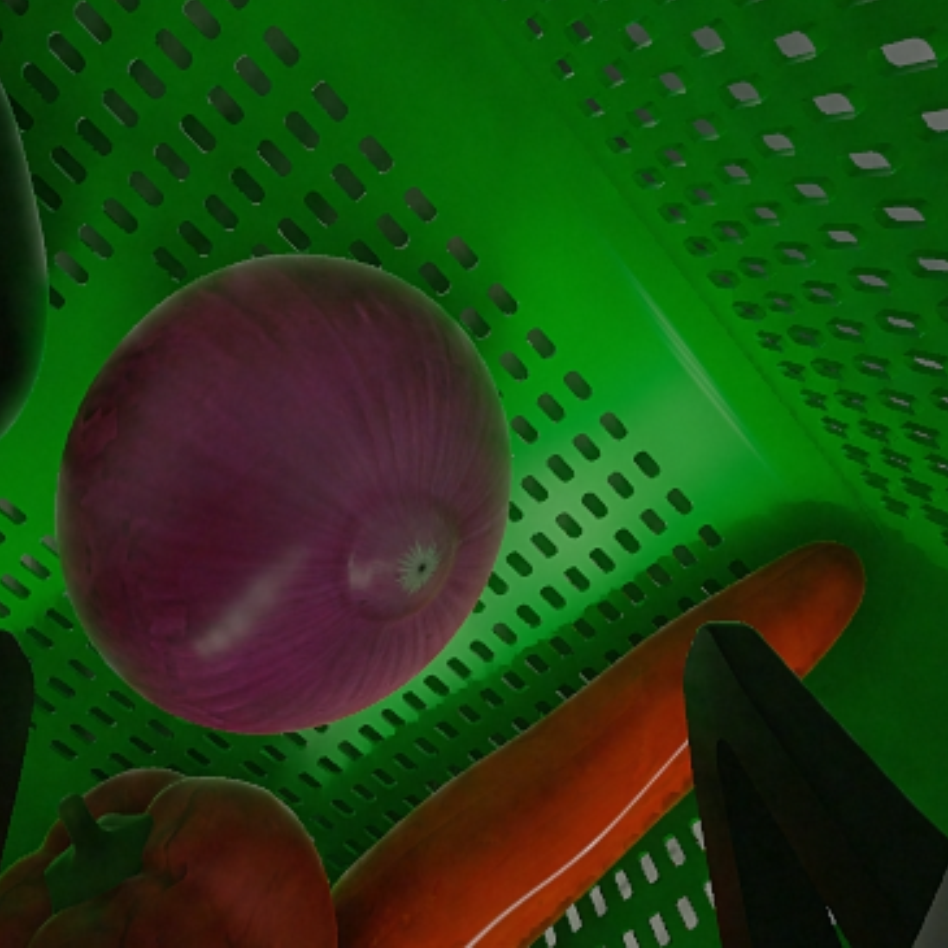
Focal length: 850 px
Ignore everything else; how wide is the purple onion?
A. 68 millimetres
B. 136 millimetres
A

